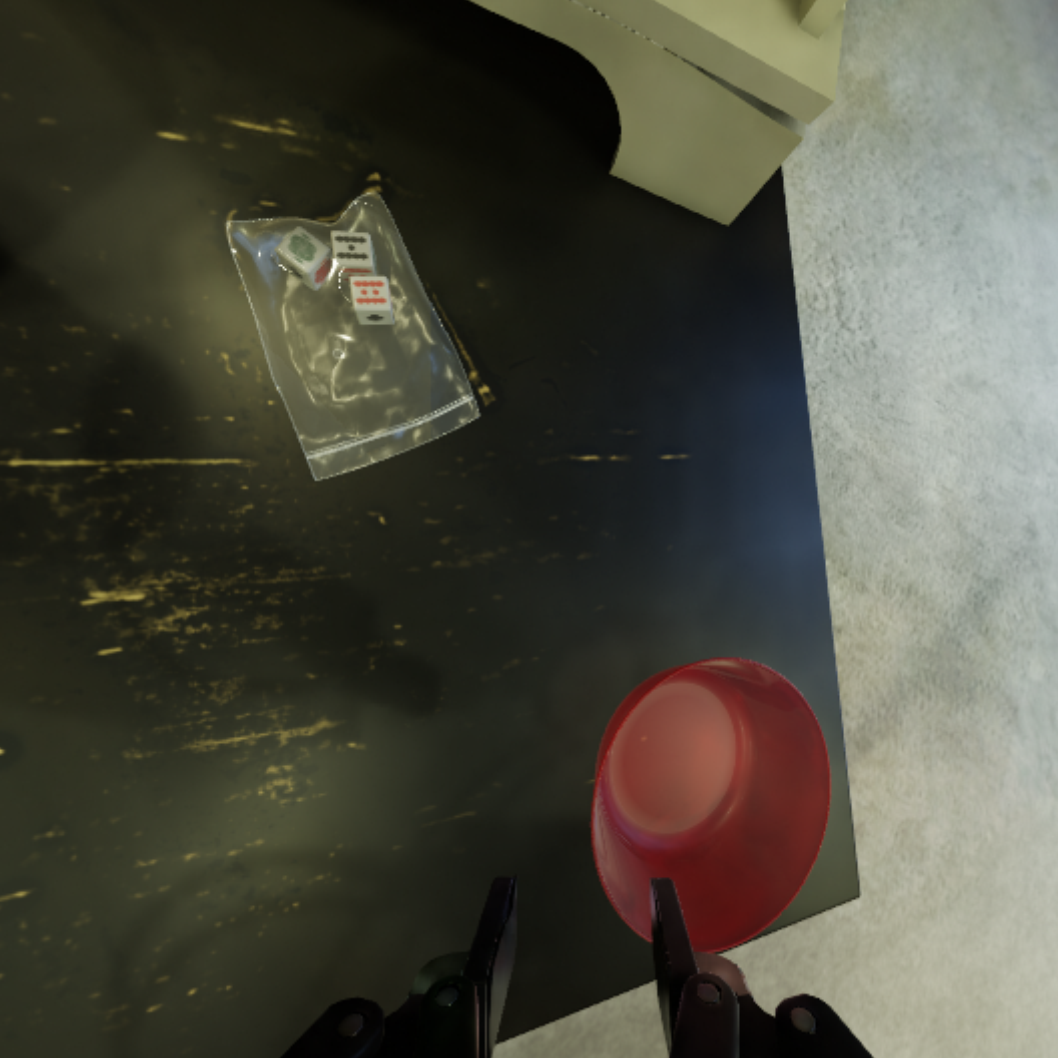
how long is the small clear bag
Looks like 107 millimeters.
would the small clear bag be more than 30 millimeters across
Yes or no?
yes
which is deeper the red bowl or the cream shelf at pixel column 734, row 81
Probably the red bowl.
